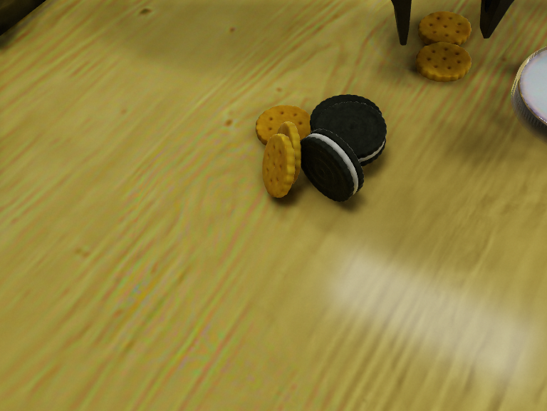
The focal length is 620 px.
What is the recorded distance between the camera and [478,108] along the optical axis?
373 millimetres

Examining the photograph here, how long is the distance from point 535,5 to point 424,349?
0.894 feet

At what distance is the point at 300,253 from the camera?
0.32 m

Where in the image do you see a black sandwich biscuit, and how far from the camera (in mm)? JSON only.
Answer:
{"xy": [320, 156], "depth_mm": 319}

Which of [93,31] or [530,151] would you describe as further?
[93,31]

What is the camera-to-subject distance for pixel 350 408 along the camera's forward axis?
272 millimetres

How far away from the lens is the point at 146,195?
0.36m

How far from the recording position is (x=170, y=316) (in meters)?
0.31

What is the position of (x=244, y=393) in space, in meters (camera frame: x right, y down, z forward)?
(-0.013, 0.085, 0.280)

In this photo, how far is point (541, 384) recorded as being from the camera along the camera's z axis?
270 millimetres

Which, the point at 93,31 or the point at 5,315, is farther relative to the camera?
the point at 93,31

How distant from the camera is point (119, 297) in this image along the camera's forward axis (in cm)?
31.7

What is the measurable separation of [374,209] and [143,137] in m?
0.15

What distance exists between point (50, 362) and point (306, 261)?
134 millimetres

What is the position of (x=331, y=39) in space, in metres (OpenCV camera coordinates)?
(0.040, -0.114, 0.425)

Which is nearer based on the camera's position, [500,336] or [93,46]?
[500,336]

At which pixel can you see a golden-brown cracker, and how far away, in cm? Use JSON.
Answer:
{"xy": [441, 70], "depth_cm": 38.8}

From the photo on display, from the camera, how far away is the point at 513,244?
314 millimetres

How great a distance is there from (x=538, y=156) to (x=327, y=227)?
0.416ft
